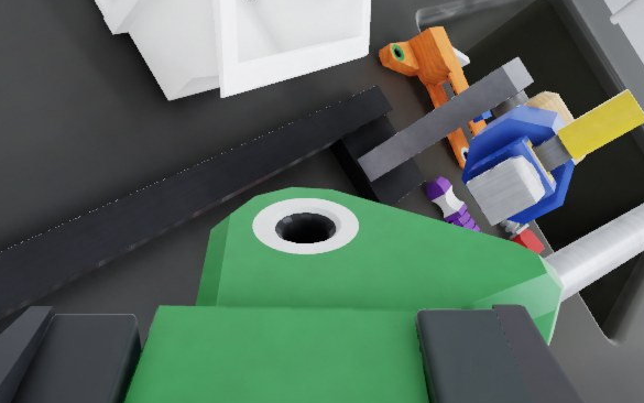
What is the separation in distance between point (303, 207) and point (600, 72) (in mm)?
1064

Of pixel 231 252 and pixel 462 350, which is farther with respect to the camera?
pixel 231 252

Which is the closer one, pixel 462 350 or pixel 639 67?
pixel 462 350

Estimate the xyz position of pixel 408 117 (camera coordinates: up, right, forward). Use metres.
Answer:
(0.077, 0.079, 0.585)

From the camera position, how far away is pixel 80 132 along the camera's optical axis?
0.356m

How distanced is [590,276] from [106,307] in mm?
265

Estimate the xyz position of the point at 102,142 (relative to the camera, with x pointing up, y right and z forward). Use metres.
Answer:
(0.034, -0.125, 0.362)

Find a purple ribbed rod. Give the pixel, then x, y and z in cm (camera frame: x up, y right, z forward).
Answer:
(437, 188), at (1.1, 9.8, 54.4)

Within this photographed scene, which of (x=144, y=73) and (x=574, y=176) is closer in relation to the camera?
(x=144, y=73)

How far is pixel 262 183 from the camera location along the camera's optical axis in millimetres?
431

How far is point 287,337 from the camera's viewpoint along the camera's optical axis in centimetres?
7.7

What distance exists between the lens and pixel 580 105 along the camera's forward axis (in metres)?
1.091

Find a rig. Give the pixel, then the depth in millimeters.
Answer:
(395,170), 510 millimeters

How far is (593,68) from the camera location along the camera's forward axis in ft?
3.475

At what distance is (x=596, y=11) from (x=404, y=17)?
0.621 meters

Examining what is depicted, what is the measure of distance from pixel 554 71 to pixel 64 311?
985 mm

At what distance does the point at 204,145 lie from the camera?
0.411m

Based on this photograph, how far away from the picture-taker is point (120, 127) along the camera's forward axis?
37.4 centimetres

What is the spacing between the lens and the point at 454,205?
549 millimetres

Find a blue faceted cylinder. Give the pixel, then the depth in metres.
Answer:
(491, 163), 0.319 metres
